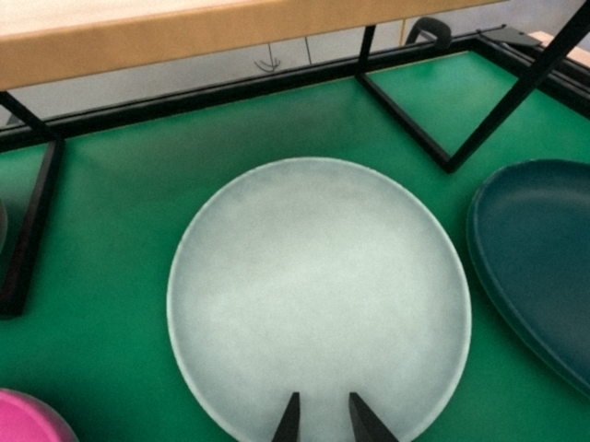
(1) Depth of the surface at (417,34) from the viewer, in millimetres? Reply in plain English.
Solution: The camera is 356 mm from the surface at (417,34).
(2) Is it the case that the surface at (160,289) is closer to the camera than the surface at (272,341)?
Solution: no
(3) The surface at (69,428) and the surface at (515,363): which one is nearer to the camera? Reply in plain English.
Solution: The nearer one is the surface at (69,428).
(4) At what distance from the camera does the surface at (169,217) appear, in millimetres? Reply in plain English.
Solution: Maybe 198 mm.
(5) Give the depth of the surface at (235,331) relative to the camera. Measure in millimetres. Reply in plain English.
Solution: It's roughly 144 mm from the lens.
